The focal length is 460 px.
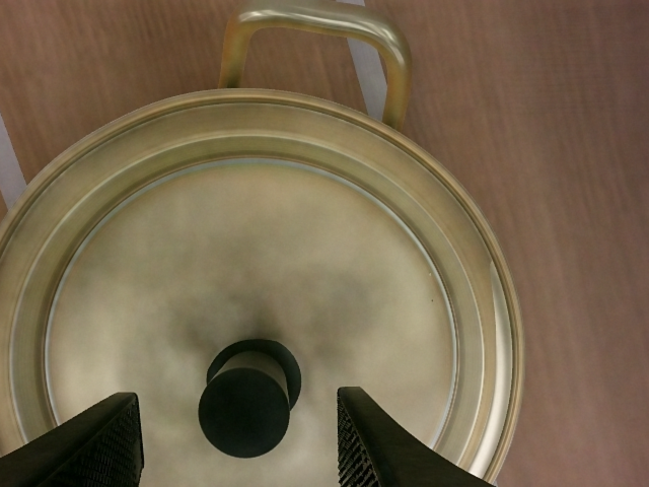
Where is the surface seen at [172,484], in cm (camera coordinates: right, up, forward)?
(-4.7, -7.5, 14.2)

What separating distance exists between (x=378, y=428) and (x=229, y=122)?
90mm

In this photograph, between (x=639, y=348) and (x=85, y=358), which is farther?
(x=639, y=348)

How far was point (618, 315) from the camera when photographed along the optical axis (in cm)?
22.1

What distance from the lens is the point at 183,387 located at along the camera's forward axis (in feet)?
0.448

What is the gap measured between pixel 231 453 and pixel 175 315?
0.042 m

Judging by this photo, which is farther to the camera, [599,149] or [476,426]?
[599,149]

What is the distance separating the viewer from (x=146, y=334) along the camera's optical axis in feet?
0.439

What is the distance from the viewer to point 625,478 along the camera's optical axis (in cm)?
23.0

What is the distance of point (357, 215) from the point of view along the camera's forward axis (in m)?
0.141

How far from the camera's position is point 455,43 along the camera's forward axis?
203mm

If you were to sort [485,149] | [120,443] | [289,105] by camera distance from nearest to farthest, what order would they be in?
[120,443] → [289,105] → [485,149]

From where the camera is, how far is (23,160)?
0.195m

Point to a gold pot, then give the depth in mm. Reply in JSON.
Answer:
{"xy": [308, 18], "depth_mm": 108}

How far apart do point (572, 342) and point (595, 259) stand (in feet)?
0.132

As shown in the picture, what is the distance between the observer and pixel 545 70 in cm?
20.7

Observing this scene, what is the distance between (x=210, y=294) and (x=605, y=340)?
0.626ft

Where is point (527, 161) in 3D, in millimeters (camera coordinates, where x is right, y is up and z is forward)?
(91, 37, 211)
